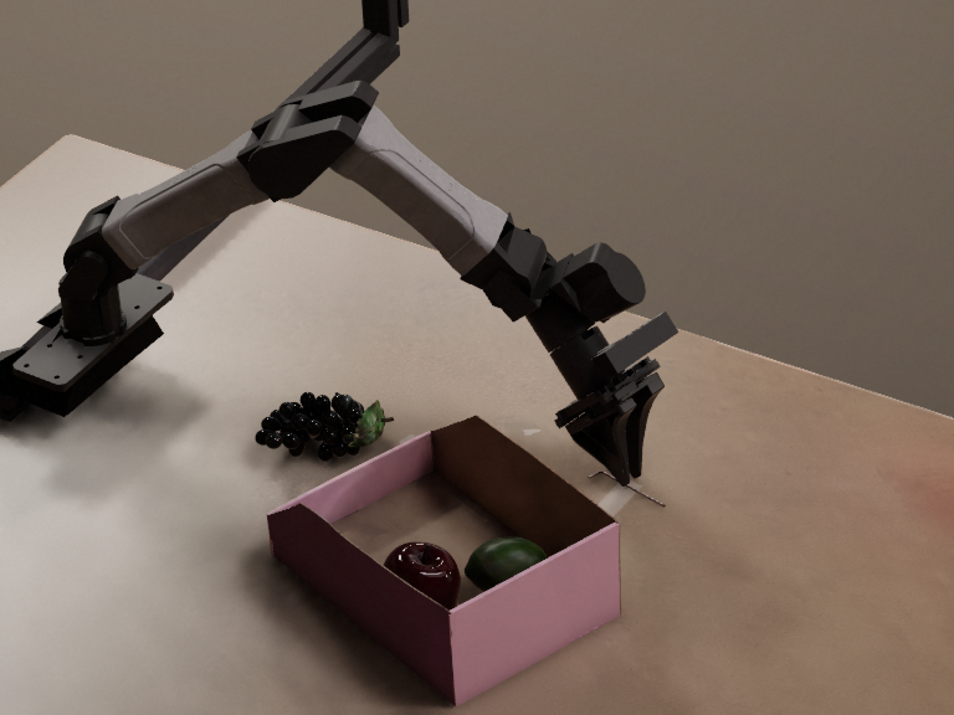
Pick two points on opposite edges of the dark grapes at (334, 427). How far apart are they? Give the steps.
True size ≈ 11.9 cm
Edge pixels: (268, 417), (381, 435)
Size in pixels = √((381 - 268)² + (435 - 417)²) = 114 px
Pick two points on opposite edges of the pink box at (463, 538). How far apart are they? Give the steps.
True size ≈ 24.4 cm
Edge pixels: (378, 642), (534, 455)
Size in pixels = √((534 - 378)² + (642 - 455)²) = 244 px
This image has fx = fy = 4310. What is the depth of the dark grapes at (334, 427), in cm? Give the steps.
Depth = focal length × true size / size in pixels = 4310 × 11.9 / 114 = 449.9 cm
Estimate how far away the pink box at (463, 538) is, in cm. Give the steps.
Depth = focal length × true size / size in pixels = 4310 × 24.4 / 244 = 431.0 cm
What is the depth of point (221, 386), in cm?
457.8
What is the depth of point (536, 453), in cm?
444.7
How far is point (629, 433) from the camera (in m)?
4.374
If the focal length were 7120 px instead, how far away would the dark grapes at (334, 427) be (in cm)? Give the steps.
Depth = focal length × true size / size in pixels = 7120 × 11.9 / 114 = 743.2 cm
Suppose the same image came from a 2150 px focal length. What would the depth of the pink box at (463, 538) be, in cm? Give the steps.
Depth = focal length × true size / size in pixels = 2150 × 24.4 / 244 = 215.0 cm
